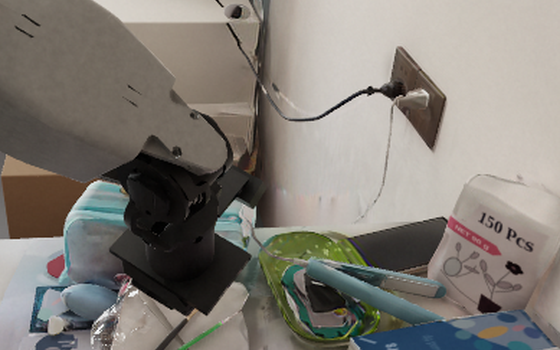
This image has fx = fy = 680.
Query: distance camera pixel 111,110
Give it in inches. Roughly is fine. Return JSON.
Result: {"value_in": 16}
Query: Of the two, the light blue hair straightener at 413,314 and pixel 160,183, which one is farther back? Return JSON.
Result: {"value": "light blue hair straightener at 413,314"}
Query: the depth at the white pouch at 518,219? Give it in inches. Roughly is fine. Return JSON.
Result: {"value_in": 29}
Query: How far is the white pouch at 518,219 away from the light blue hair straightener at 413,314? Give it in inches. Roughly is fine. Return JSON.
Result: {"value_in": 6}
Query: Please tell me the depth of pixel 559,229 as seen from the camera. Give it in inches. Roughly is fine. Return JSON.
Result: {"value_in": 28}
Query: How far is pixel 413,326 from where the picture was taken? Give it in inches. Roughly is fine. Return JSON.
Result: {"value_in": 28}
